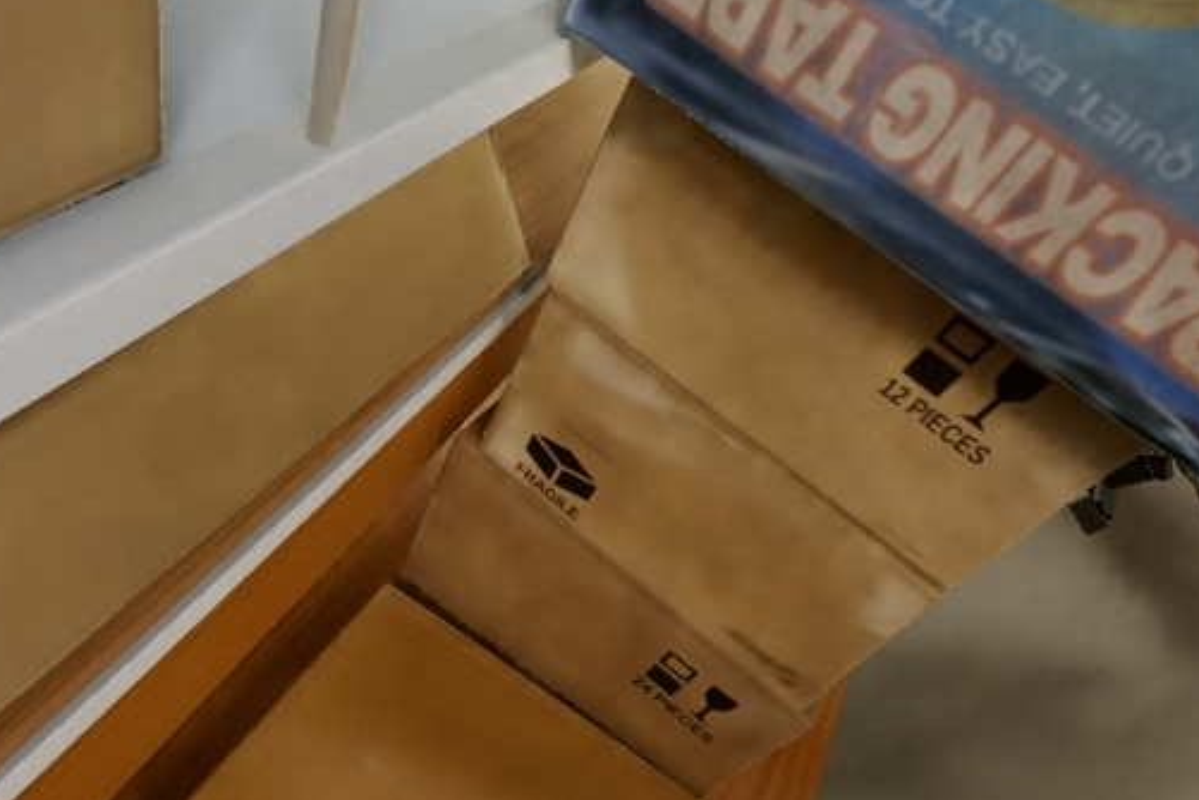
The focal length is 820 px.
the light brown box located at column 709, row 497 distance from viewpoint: 527 mm.
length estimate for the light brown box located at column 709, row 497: 300 mm.
